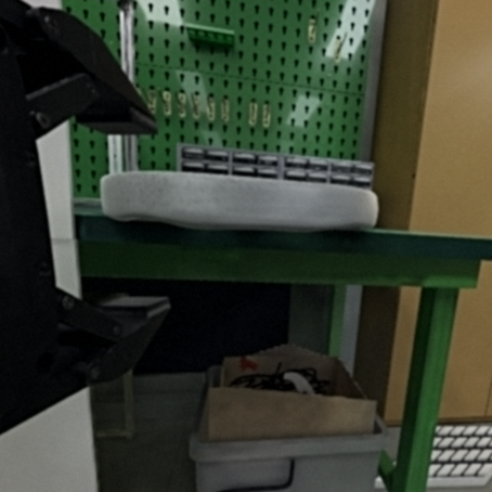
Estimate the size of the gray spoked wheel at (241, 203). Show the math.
Real span ≈ 23.4 cm
Edges: (100, 194), (376, 212)
Apparent span = √((376 - 100)² + (212 - 194)²) = 277 px
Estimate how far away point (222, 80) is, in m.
1.047
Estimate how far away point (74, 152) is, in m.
1.018
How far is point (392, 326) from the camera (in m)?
1.198
